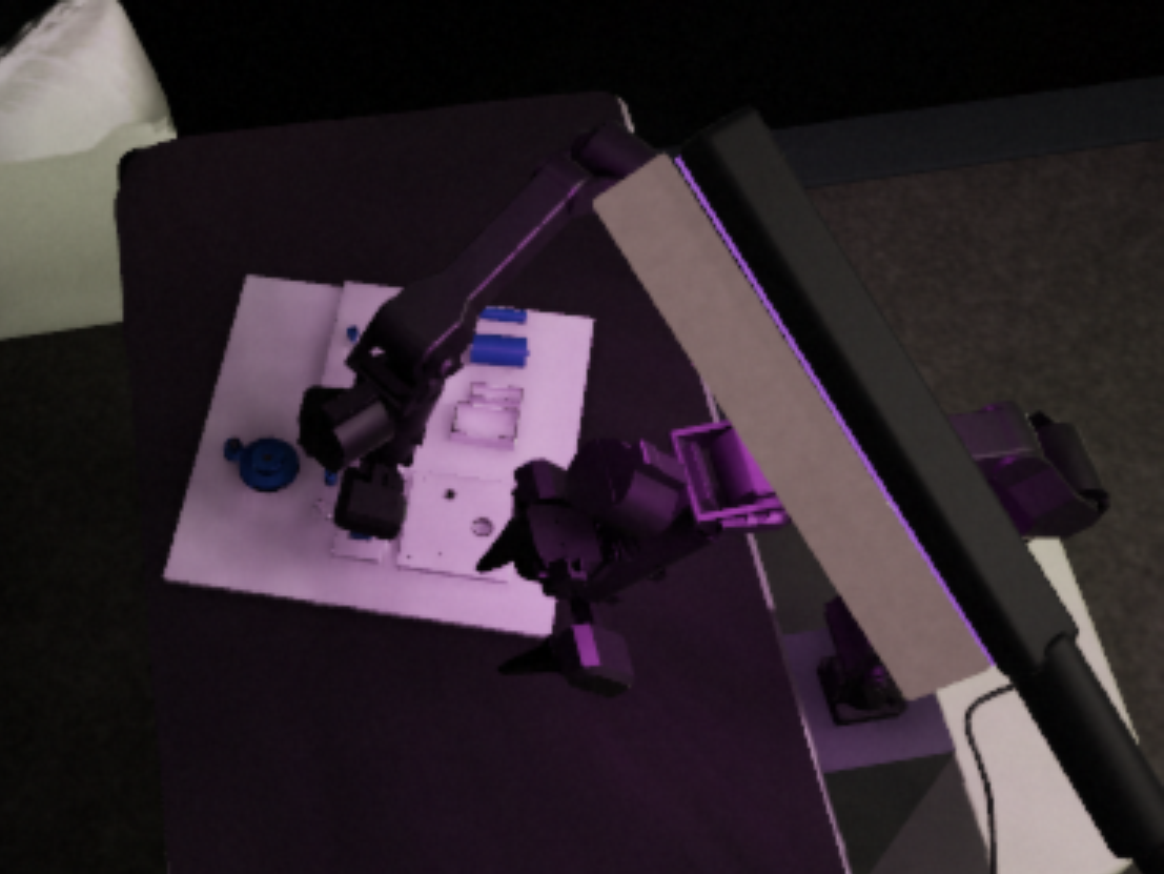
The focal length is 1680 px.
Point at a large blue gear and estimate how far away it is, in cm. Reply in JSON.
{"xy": [288, 465], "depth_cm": 170.4}
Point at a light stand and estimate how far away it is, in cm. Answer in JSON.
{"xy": [963, 556], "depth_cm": 96.7}
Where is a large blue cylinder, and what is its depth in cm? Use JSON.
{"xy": [506, 354], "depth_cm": 174.7}
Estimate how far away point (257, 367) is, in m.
1.782
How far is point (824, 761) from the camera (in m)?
1.537
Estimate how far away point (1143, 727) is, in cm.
243.5
